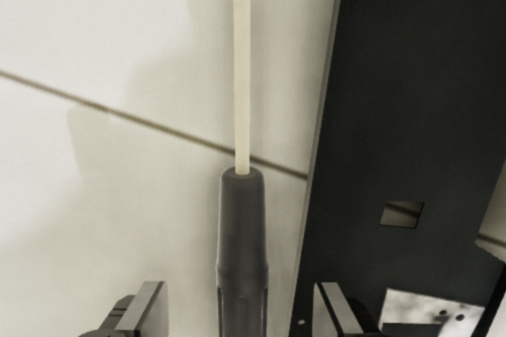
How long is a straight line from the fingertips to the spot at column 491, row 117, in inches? 3.9 inches
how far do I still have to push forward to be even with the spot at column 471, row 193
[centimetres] 1.5 centimetres
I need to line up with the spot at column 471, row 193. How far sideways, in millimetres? Right: 77 millimetres
